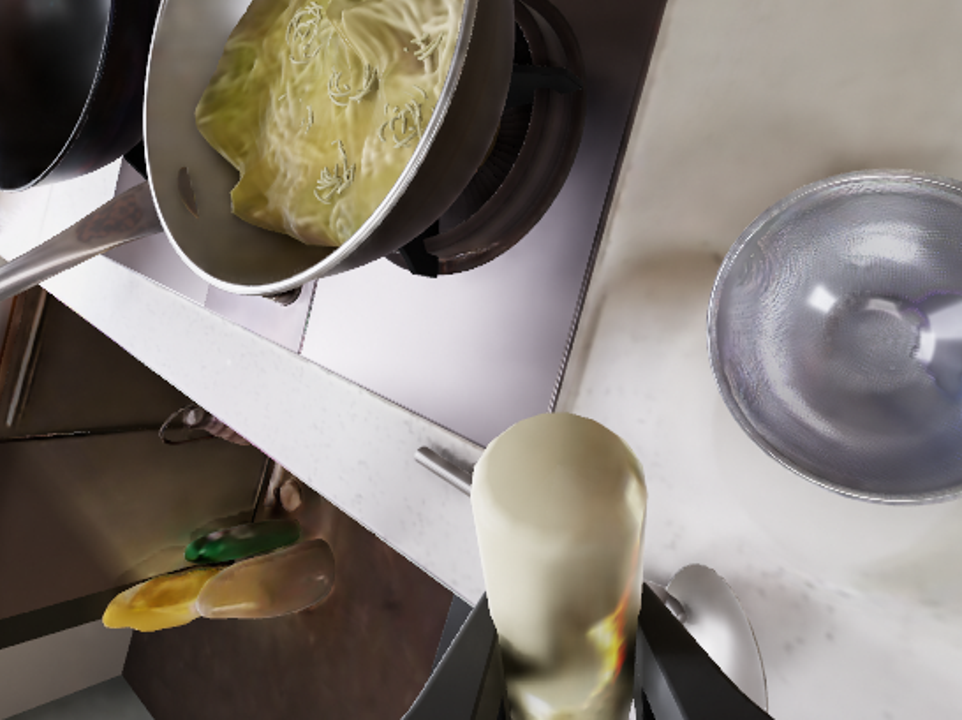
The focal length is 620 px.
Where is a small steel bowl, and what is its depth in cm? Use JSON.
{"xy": [843, 321], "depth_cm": 34.3}
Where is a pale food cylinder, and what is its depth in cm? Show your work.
Position in the image: (569, 659)
Edge pixels: (483, 565), (642, 565)
Apparent size = 642 − 483 = 159 px
Physical size ≈ 2.0 cm
Depth = focal length × physical size / apparent size = 620 × 2.0 / 159 = 7.8 cm
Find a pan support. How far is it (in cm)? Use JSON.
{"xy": [525, 183], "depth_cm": 43.2}
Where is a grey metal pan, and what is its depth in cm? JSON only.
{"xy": [219, 95], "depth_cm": 46.9}
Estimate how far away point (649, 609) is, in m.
0.088
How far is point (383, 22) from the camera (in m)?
0.376
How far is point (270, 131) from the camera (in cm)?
44.9
